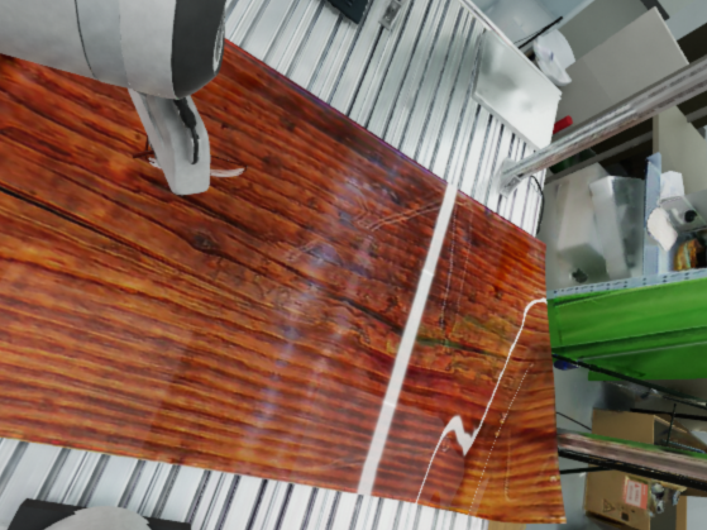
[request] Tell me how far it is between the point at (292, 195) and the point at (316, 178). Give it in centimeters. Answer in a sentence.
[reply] The estimated distance from the point at (316, 178) to the point at (292, 195) is 5.6 cm.
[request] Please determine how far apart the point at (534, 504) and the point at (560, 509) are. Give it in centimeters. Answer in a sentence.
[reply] A straight line from the point at (534, 504) to the point at (560, 509) would be 4.1 cm long.
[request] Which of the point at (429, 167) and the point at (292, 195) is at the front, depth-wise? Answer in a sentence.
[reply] Checking the point at (429, 167) against the point at (292, 195), the one with less depth is the point at (292, 195).
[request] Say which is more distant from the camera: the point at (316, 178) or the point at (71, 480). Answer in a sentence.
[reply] Between the point at (316, 178) and the point at (71, 480), the more distant from the lens is the point at (316, 178).
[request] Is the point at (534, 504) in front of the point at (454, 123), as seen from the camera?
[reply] Yes
